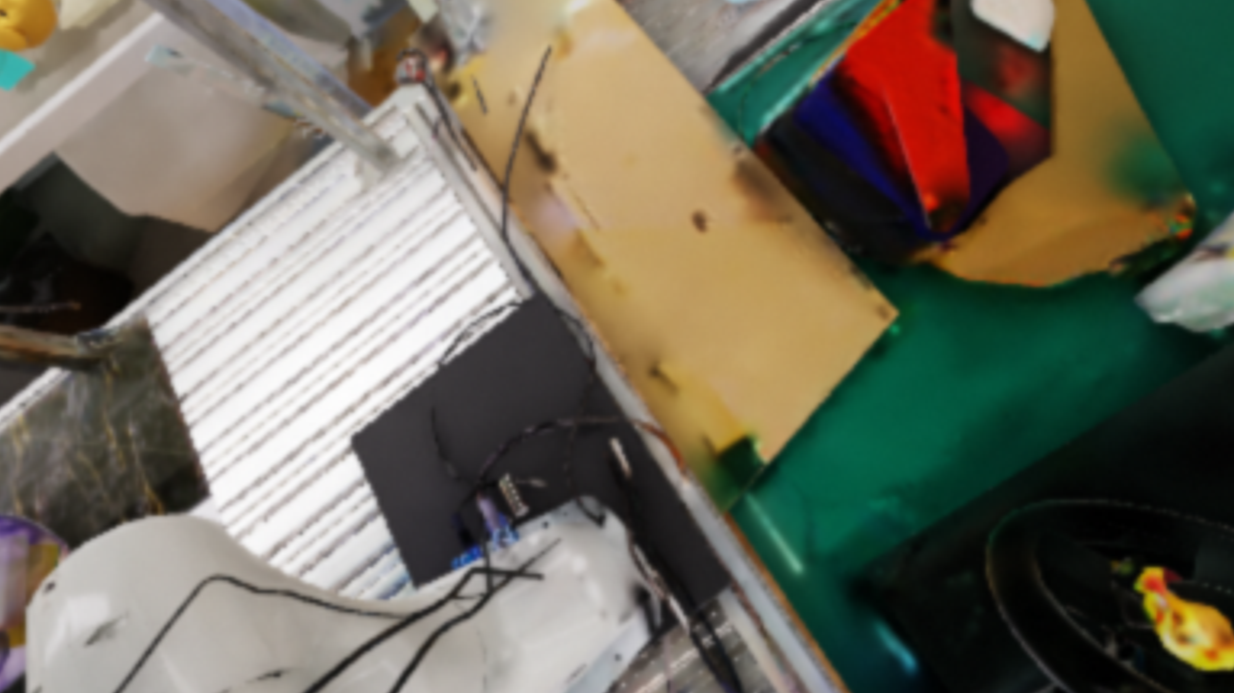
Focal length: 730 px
Length of the straight line joining the cardboard sheet at (639, 169) and the folded fabric at (810, 165)? (Unit: cm) Leave out the unit. 19.7
The cardboard sheet at (639, 169) — depth? (Unit: cm) Leave out the unit. 85.3
How much is the width of the cardboard sheet at (639, 169)? (Unit: cm) Leave out the unit. 25.6
Give me the range from the camera to the folded fabric at (810, 165). (Unit: cm) Leave out the unit. 80.4
